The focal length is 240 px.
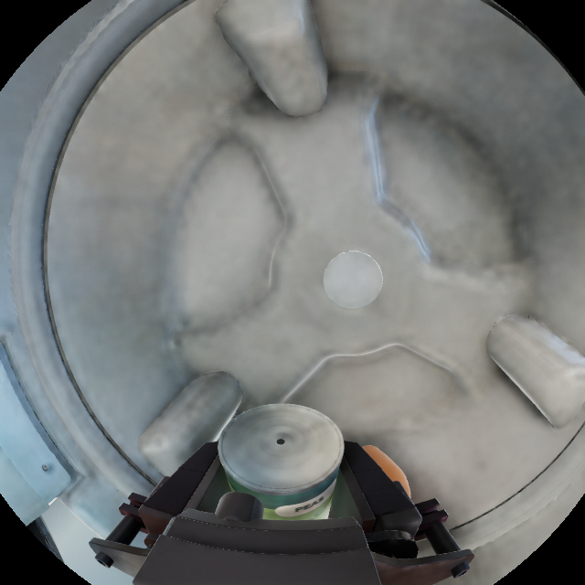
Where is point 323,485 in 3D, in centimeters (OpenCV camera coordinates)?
(0.9, 5.9, 5.8)

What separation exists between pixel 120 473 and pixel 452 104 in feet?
0.76

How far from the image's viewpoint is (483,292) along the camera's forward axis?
0.308 ft

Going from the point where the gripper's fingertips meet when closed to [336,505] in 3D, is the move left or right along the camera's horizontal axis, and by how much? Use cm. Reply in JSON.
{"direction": "right", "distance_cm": 2.0}

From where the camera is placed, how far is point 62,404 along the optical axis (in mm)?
63

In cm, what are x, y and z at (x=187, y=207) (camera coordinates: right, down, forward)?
(-5.9, -4.8, 12.4)

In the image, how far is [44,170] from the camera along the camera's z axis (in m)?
0.04

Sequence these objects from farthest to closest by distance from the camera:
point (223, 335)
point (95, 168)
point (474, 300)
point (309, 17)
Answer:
point (223, 335) → point (474, 300) → point (95, 168) → point (309, 17)

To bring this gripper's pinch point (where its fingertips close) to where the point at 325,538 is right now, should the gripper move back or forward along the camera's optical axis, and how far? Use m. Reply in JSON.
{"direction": "back", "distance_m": 0.070}

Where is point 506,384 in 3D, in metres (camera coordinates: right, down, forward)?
(0.117, 0.050, 0.090)

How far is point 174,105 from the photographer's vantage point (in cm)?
7.3

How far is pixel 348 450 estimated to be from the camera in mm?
77

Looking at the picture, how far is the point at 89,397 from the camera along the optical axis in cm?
7.4

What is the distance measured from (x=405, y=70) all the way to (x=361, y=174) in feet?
0.20

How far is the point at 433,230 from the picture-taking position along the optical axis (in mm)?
104

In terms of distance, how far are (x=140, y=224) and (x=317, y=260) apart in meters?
0.09

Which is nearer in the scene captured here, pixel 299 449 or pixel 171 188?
pixel 299 449

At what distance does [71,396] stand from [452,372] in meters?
0.19

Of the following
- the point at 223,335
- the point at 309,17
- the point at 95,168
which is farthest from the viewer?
the point at 223,335

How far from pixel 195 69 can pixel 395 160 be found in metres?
0.10

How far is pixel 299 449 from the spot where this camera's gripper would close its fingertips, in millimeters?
29

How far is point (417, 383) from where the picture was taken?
123 mm

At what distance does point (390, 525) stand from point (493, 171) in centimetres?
15.5

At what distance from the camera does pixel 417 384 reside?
0.403ft

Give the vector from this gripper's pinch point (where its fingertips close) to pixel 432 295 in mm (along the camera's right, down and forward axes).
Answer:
(68, -72, 12)

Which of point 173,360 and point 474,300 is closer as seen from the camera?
point 474,300
